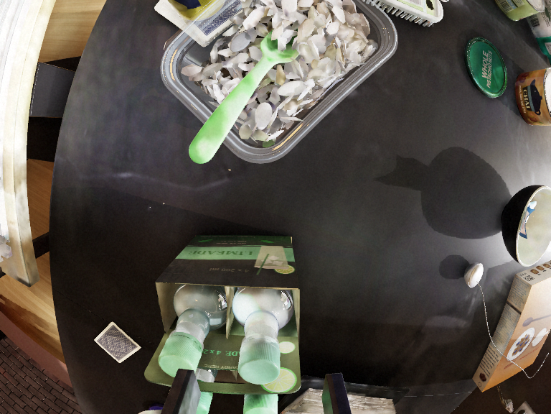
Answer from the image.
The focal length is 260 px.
straight-line distance the single playing card located at 118,347 to the green lid located at 491,70 (metres) ... 0.71
nearest pick (the spot at 335,317, the green plastic utensil located at 205,144) ... green plastic utensil located at 205,144
the spot at 260,362 z distance from camera (metres) ... 0.13
closer: the green lid located at 491,70 or the single playing card located at 118,347 ... green lid
